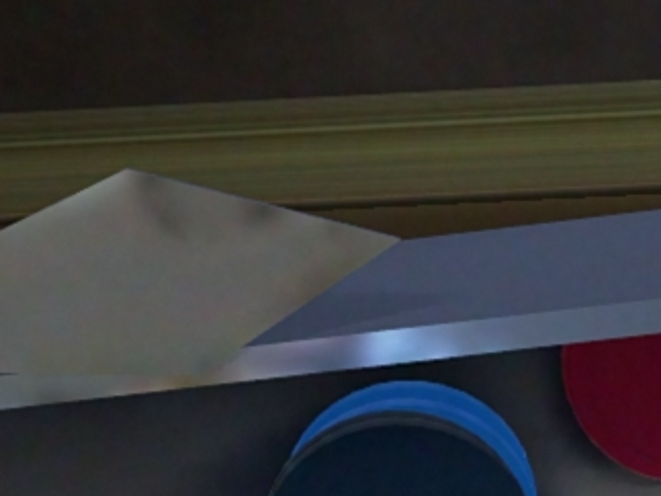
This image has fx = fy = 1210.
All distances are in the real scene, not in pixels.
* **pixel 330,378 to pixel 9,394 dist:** 7 cm.
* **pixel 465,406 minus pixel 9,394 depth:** 5 cm.
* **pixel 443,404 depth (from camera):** 20 cm.
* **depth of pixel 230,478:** 22 cm.
